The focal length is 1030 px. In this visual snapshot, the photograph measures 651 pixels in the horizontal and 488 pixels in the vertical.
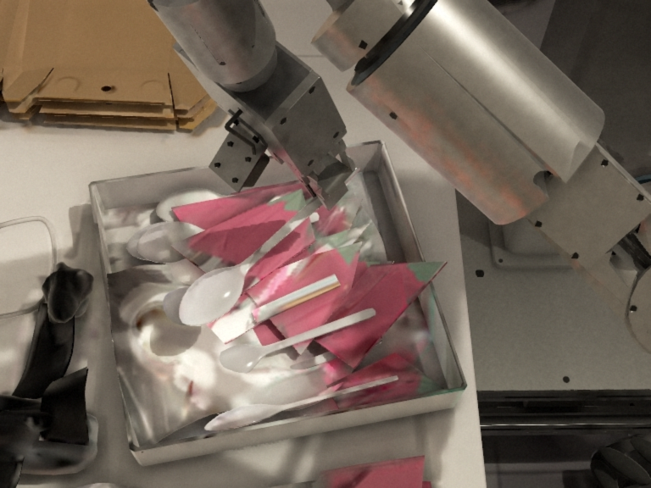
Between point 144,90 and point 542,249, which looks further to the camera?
point 542,249

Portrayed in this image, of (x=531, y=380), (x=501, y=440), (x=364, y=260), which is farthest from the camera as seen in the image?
(x=501, y=440)

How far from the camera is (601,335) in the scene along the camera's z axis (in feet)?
4.732

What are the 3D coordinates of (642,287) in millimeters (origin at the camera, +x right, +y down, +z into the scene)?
(150, 21, 488)

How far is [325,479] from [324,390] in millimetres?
72

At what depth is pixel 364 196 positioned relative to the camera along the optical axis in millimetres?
897

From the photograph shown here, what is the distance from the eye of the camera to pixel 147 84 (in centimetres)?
91.5

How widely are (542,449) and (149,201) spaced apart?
103.2 cm

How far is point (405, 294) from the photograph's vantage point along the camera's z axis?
2.637 ft

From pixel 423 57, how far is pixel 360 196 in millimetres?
471

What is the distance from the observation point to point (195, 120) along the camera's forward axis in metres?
0.928

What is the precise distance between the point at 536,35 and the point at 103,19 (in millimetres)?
1391

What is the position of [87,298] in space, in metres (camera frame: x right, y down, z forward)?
(-0.188, 0.043, 0.813)

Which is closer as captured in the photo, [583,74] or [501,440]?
[583,74]

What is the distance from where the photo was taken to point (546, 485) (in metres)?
1.666

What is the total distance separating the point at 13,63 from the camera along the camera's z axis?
93.0cm

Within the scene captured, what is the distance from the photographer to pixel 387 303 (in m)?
0.803
